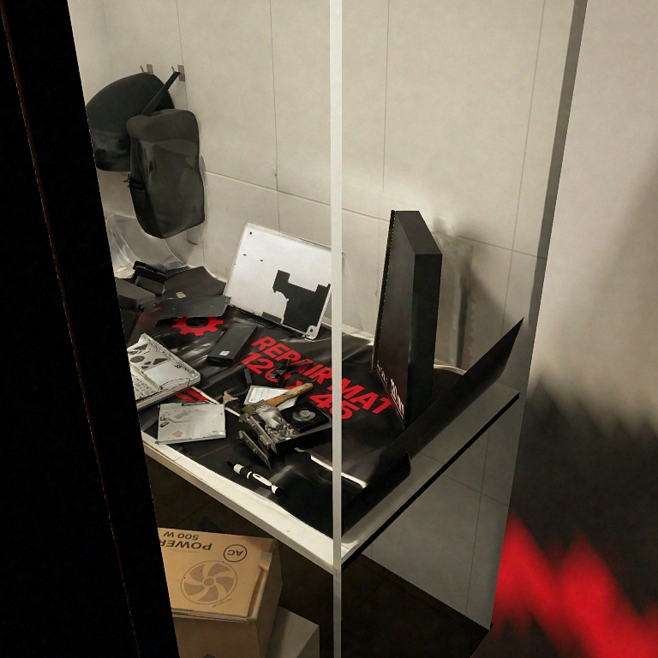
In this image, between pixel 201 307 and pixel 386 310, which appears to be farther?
pixel 201 307

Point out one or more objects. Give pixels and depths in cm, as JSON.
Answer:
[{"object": "black printed box", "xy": [403, 369], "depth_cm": 129.6}, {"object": "black battery", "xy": [225, 354], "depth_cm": 156.1}, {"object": "dark grey panel", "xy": [196, 308], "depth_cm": 176.4}, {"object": "silver optical drive", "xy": [188, 419], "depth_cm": 136.9}, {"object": "black hanging bag", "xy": [170, 202], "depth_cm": 177.9}, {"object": "silver laptop bottom case", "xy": [293, 274], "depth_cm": 171.0}]

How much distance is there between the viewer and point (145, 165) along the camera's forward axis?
1714 mm

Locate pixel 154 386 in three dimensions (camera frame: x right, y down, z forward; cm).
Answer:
(-36.3, 12.0, 146.5)

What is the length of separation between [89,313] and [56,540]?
0.664 ft

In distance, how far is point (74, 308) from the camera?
54.5 cm

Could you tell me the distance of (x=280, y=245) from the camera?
174.2 centimetres

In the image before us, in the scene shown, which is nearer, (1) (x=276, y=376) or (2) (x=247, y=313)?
(1) (x=276, y=376)

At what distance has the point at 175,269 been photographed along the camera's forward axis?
6.599ft

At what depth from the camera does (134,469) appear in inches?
25.54

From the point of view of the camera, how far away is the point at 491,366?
136.9 centimetres

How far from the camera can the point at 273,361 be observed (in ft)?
5.14

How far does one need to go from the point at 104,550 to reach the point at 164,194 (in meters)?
1.25

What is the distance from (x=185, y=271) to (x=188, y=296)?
126mm

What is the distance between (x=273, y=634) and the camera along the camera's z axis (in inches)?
49.41

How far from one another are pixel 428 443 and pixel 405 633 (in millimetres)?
779

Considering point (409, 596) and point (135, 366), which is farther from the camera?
point (409, 596)

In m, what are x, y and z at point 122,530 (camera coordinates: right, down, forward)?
(-0.194, 0.189, 0.661)
